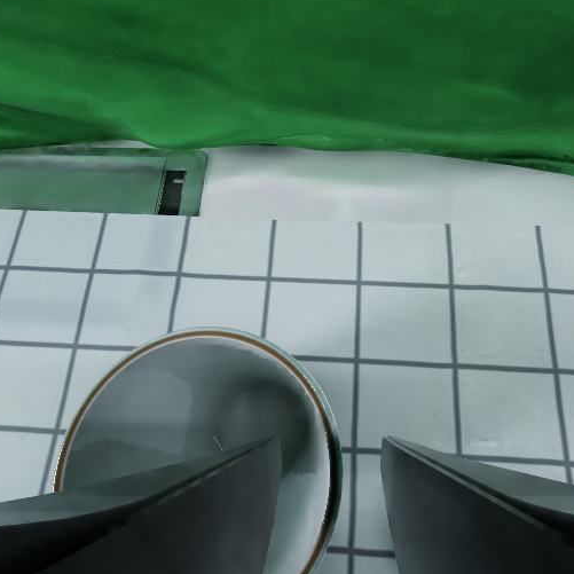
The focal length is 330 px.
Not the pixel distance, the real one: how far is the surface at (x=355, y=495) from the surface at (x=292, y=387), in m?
Roughly 0.056 m.

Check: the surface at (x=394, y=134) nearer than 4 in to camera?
No.

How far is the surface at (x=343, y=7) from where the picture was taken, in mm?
Roughly 126 mm.

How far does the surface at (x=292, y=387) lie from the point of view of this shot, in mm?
Roughly 147 mm.

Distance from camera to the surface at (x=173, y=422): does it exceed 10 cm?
Yes.

